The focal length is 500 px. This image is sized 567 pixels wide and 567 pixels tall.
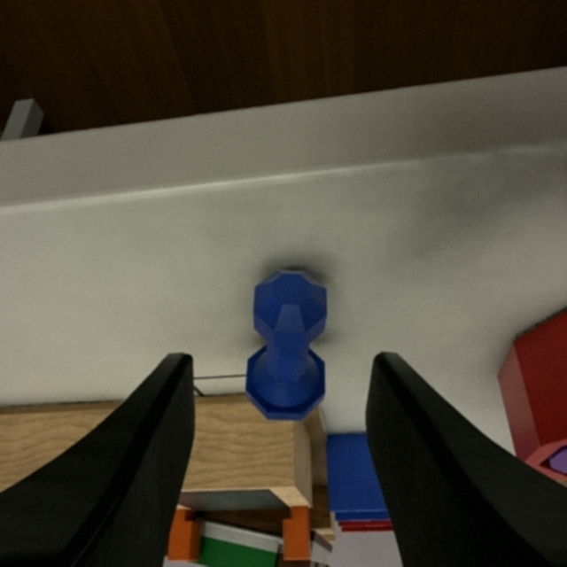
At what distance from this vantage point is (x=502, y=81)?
4.48 inches

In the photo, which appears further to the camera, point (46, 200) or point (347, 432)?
point (347, 432)

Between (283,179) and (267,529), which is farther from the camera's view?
(267,529)

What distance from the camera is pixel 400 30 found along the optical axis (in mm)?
867

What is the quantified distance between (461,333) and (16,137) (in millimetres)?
978

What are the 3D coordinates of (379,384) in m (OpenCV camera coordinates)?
(0.022, 0.023, 0.114)

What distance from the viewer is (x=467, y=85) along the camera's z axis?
11.5 centimetres

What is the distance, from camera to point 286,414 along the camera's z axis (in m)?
0.168

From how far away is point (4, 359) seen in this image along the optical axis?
199mm

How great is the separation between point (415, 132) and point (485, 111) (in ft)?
0.053

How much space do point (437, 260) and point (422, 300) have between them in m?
0.024

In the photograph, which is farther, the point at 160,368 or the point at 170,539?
the point at 170,539

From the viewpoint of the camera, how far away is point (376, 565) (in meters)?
0.578

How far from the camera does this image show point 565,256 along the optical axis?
0.454 feet

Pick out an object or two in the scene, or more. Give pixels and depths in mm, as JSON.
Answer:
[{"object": "blue peg", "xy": [285, 308], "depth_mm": 129}]

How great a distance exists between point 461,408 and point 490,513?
21.6cm

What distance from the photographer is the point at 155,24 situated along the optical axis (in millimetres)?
853

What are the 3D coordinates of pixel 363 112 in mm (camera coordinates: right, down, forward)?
(19, -40, 116)
